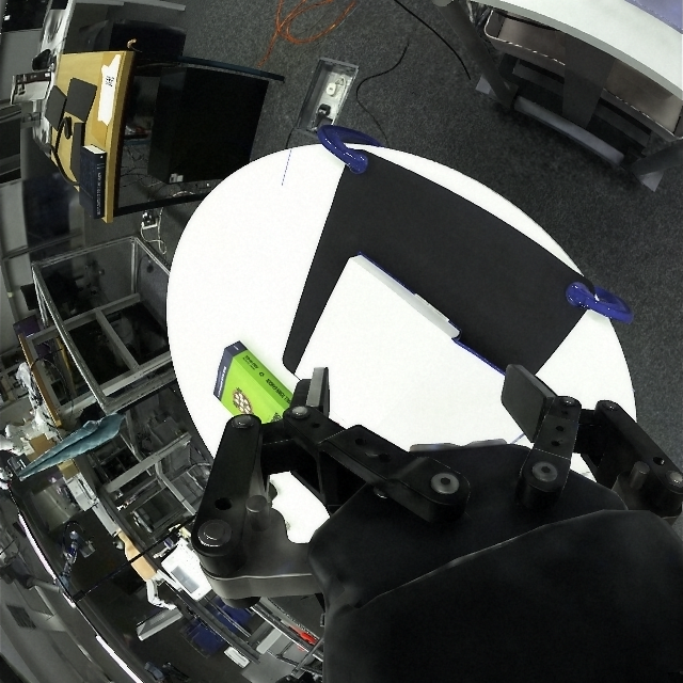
1. what is distance of the point at <253, 234> to the camera
Answer in m. Just the number.
0.592
2. How distant is the point at <393, 471> from the dark book located at <89, 175> in m? Just the number.
1.320
3. From this vantage point, how far off is the point at <388, 434> in m? Just the number.
0.544
4. Of the point at <416, 453> and the dark book located at <89, 175>, which one is farther from the camera?
dark book located at <89, 175>
5. Can you see whether the point at <493, 280> or the point at <393, 471> is farther from the camera?
point at <493, 280>
6. What's the camera depth reading for the point at <482, 199> in m? Just the number.
0.362
7. please estimate depth for the point at <316, 289>
Answer in m. Just the number.
0.557
8. Judging from the image, how far is the point at <482, 199> from the point at <316, 289> in m? Just the number.
0.299
